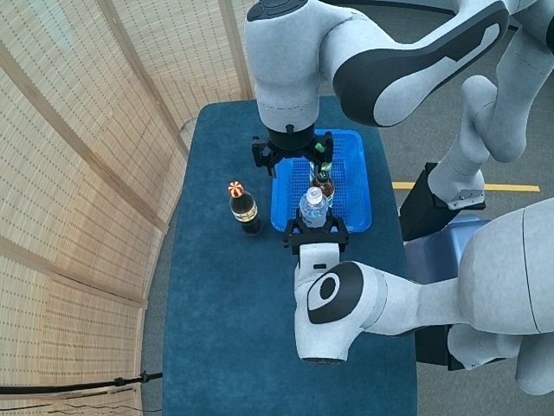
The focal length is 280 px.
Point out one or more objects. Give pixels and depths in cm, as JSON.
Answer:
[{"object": "cola bottle", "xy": [247, 212], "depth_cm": 68.7}]

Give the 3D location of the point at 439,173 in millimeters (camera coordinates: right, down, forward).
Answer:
(506, -107, 764)

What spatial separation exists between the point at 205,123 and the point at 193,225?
450 millimetres

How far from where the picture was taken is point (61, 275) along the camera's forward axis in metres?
0.885

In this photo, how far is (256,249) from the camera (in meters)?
0.812

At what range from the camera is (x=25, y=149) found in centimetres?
68.0

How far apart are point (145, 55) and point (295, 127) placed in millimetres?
1189

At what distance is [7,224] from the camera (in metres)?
0.631

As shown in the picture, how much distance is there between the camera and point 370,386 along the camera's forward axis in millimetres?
602

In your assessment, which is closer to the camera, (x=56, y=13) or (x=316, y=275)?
(x=316, y=275)

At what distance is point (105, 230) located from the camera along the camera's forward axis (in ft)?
3.824

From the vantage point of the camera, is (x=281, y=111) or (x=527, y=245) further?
(x=281, y=111)

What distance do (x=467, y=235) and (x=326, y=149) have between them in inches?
23.50

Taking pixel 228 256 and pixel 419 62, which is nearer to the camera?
pixel 419 62

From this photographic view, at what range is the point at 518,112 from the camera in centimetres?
41.6

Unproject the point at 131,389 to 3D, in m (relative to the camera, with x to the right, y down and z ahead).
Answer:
(-0.828, 1.029, 1.196)

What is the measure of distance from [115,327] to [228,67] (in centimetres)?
149.7

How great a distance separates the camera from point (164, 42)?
109.3 centimetres
